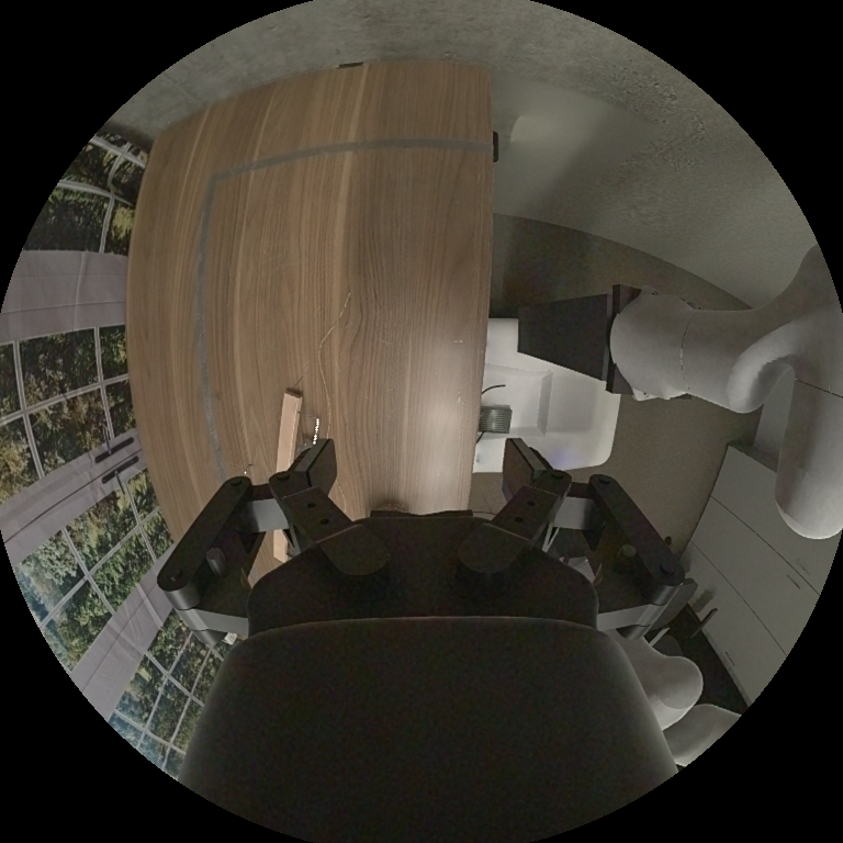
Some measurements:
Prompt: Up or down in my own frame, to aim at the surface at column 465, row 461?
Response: down

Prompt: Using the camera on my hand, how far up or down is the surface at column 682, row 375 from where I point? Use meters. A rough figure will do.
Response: 0.03 m up

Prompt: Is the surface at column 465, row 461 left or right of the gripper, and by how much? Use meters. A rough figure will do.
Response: 0.07 m to the right

